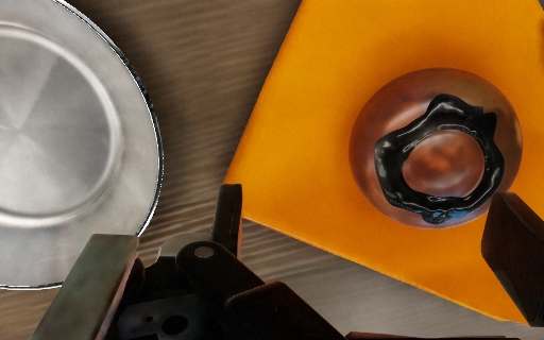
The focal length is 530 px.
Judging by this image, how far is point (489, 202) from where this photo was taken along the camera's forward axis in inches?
7.96

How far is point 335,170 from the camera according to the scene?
0.226 meters

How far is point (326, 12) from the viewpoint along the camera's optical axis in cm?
20.0

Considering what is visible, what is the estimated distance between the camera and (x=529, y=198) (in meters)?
0.228

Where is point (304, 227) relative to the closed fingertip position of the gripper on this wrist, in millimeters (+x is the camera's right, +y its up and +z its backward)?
(-14, -15, -65)

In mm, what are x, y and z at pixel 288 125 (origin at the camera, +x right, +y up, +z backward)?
(7, 18, -219)

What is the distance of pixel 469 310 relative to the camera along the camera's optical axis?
272mm

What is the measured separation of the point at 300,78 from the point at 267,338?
138 millimetres

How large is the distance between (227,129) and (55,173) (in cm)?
8.2

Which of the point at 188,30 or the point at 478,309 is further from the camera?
the point at 478,309

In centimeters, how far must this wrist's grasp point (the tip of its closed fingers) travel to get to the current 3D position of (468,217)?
5.8

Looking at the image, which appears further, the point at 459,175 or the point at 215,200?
the point at 215,200

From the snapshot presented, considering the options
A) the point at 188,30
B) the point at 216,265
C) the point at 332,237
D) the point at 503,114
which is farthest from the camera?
the point at 332,237

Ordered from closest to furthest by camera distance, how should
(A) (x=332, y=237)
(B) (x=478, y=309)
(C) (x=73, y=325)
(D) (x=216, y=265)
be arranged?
1. (C) (x=73, y=325)
2. (D) (x=216, y=265)
3. (A) (x=332, y=237)
4. (B) (x=478, y=309)

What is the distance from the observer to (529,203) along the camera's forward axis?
0.752 feet

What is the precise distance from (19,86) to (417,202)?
0.560ft

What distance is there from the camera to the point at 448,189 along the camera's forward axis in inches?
7.75

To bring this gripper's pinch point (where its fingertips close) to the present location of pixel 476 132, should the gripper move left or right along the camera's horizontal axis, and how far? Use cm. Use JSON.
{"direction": "right", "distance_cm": 4.4}

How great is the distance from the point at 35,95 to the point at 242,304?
0.568 ft

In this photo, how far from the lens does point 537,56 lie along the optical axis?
0.670ft

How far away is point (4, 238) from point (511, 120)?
0.224 metres

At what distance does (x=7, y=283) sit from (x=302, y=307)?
0.634 feet

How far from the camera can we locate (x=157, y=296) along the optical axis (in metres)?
0.112

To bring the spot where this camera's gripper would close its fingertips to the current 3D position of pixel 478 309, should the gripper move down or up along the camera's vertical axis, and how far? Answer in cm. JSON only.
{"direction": "down", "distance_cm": 5.8}

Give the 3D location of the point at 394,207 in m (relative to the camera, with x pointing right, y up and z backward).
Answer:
(0.047, -0.015, -0.205)

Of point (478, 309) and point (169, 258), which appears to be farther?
point (478, 309)

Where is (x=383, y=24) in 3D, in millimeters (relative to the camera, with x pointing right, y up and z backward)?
(42, 55, -202)
